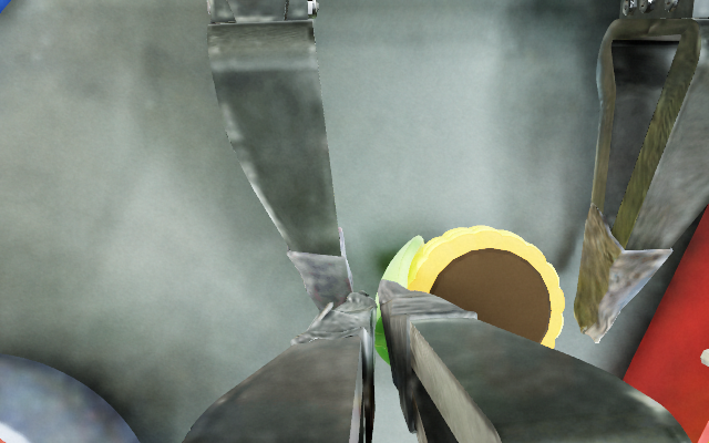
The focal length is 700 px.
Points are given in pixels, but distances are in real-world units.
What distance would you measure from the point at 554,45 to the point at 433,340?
0.118 metres

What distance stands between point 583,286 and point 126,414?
0.130 meters

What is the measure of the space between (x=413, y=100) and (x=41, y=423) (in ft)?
0.399

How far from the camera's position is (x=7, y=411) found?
0.482 feet

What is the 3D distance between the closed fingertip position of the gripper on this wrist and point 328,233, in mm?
18

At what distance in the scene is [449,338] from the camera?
0.106 meters

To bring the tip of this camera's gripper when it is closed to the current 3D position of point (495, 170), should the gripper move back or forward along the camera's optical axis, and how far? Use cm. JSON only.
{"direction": "forward", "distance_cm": 4.8}

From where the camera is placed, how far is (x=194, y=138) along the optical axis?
190mm

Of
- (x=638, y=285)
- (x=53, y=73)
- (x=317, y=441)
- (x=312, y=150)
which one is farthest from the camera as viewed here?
(x=53, y=73)

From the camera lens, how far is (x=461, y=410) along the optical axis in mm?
88

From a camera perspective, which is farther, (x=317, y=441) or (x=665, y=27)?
(x=665, y=27)

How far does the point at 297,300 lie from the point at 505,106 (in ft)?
0.261

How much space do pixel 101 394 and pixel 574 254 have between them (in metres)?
0.139

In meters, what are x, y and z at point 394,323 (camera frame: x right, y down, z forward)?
(0.007, 0.018, 0.124)

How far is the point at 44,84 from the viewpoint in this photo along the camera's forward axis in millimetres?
187

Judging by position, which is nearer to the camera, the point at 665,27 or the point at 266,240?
the point at 665,27

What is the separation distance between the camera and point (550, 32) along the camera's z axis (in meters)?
0.192

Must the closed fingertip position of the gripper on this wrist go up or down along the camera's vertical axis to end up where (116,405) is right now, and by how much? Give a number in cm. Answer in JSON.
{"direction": "down", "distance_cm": 3.5}

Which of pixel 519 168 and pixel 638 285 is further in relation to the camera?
pixel 519 168

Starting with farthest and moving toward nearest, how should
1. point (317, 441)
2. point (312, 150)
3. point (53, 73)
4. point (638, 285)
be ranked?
1. point (53, 73)
2. point (638, 285)
3. point (312, 150)
4. point (317, 441)

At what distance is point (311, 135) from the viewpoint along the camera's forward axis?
5.41 inches

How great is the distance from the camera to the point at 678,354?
0.181m

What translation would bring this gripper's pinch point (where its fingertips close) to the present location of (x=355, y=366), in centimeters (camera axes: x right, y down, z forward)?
(-0.4, 0.5, -4.4)

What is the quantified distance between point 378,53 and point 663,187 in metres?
0.082

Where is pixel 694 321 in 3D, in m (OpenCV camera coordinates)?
(0.088, 0.026, 0.180)

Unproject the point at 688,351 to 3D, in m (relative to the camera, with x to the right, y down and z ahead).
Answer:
(0.085, 0.033, 0.177)

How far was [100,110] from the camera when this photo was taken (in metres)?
0.189
